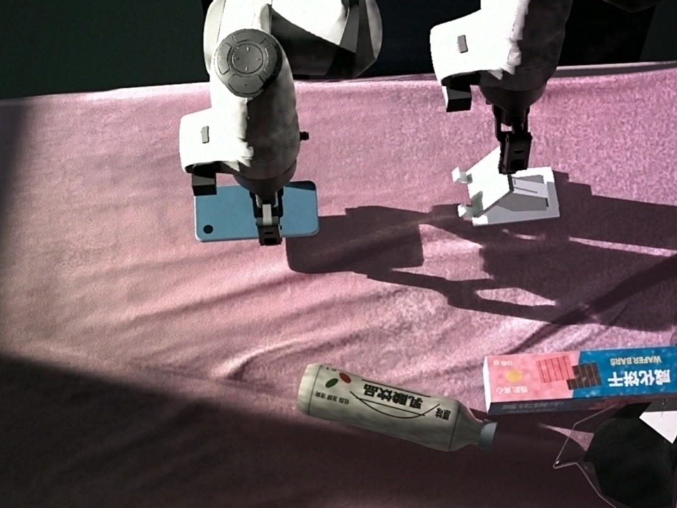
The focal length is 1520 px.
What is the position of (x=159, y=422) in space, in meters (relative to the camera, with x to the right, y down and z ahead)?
(-0.208, 0.196, 1.766)

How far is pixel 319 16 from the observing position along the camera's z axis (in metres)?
1.573

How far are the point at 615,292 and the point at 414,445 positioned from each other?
1.010ft

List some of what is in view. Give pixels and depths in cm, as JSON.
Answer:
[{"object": "white drink bottle", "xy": [460, 428], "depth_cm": 169.8}, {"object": "white phone stand", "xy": [510, 197], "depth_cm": 186.3}]

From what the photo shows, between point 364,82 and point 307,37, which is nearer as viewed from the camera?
point 307,37

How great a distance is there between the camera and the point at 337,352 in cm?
179.6

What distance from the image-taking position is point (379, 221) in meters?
1.864

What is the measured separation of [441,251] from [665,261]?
269 mm

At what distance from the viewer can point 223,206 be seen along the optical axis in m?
1.821

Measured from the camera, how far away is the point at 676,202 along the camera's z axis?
73.57 inches

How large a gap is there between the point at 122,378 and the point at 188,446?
0.117 metres

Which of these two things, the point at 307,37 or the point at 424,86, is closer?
the point at 307,37

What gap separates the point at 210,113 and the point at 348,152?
0.941 ft

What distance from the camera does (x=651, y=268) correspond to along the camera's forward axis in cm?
183.2

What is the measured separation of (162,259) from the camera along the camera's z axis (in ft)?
6.068

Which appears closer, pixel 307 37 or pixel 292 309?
pixel 307 37

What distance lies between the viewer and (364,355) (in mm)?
1794

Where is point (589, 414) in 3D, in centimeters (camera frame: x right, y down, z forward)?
(29.0, 18.5, 175.9)
